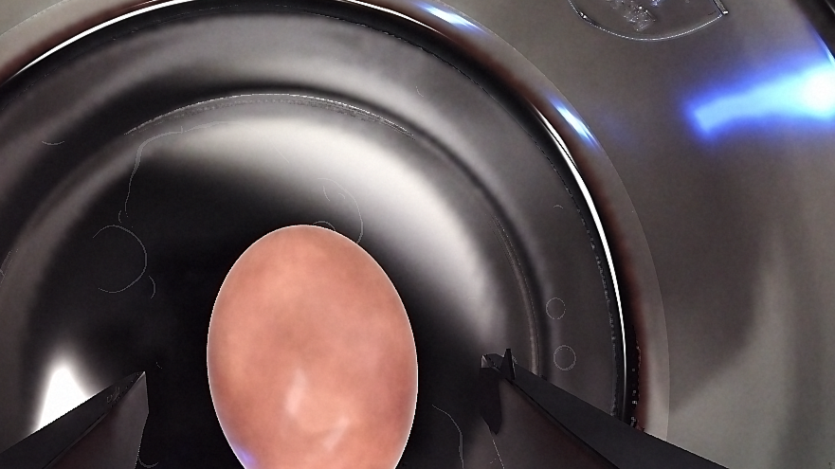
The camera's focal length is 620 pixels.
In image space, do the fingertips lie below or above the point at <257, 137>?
Below
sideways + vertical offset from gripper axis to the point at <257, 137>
Left by 0.013 m; up by 0.047 m
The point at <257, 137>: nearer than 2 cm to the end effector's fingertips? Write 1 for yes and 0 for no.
0
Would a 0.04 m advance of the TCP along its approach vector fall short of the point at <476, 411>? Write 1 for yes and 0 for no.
0
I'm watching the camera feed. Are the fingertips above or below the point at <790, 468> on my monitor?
Above
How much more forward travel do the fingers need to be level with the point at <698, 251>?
0.015 m
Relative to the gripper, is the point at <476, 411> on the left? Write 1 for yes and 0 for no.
0
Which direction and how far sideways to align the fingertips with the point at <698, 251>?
Right by 0.088 m
